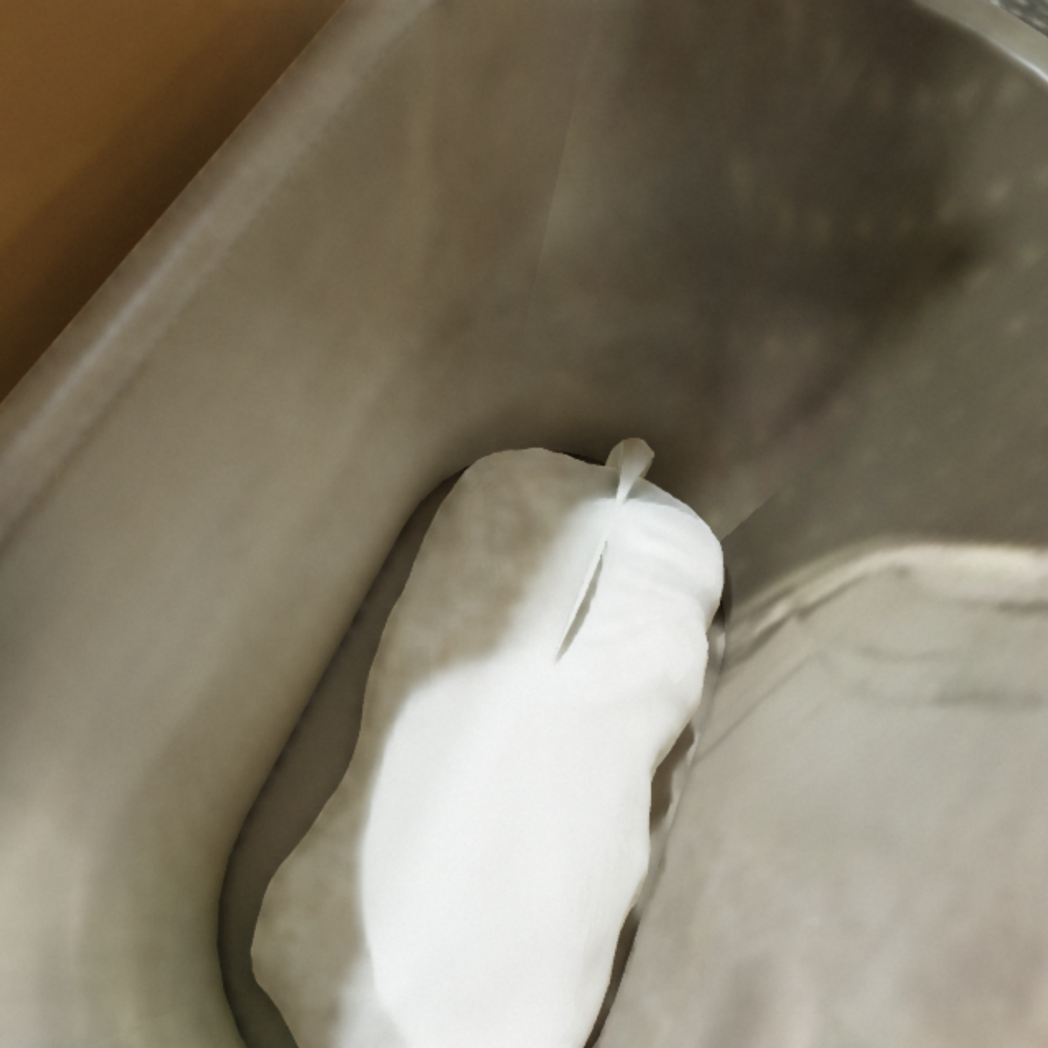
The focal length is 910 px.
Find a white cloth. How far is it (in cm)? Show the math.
Location: (507, 669)
Endpoints: (362, 706), (650, 805)
Apparent size = sqrt((650 - 362)^2 + (805 - 706)^2) = 305 px
Actual size ≈ 16.4 cm
Depth = focal length * actual size / apparent size = 910 * 16.4 / 305 = 48.9 cm
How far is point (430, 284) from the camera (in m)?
0.457
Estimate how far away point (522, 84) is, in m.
0.401
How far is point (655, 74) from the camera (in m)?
0.422
